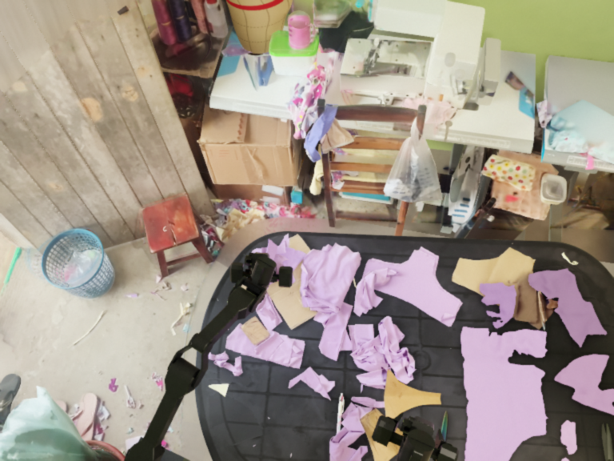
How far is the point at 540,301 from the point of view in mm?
1774

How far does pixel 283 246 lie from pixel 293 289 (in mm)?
147

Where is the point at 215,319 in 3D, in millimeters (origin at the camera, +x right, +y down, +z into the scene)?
(-237, 231, 1523)

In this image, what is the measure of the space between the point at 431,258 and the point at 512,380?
0.430 m

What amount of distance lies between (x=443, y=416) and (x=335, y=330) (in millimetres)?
392

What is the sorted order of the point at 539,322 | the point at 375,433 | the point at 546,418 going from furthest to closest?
the point at 539,322, the point at 546,418, the point at 375,433

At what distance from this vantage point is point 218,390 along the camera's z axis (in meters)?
1.708

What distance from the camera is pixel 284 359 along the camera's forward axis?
1.745 meters

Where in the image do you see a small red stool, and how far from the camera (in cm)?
(177, 215), 247.8 cm

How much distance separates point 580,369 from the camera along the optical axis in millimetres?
1682

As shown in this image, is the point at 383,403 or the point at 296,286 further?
the point at 296,286

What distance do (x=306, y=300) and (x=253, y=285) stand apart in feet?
0.850

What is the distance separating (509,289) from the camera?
1.800 metres

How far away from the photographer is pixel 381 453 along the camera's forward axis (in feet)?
5.317

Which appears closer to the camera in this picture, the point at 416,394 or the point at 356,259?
the point at 416,394

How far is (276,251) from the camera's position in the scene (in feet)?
6.106

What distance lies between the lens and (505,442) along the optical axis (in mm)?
1614

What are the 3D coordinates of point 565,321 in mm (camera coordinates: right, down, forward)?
(770, 270, 1752)

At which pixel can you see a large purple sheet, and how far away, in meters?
(509,402), 1.663 meters
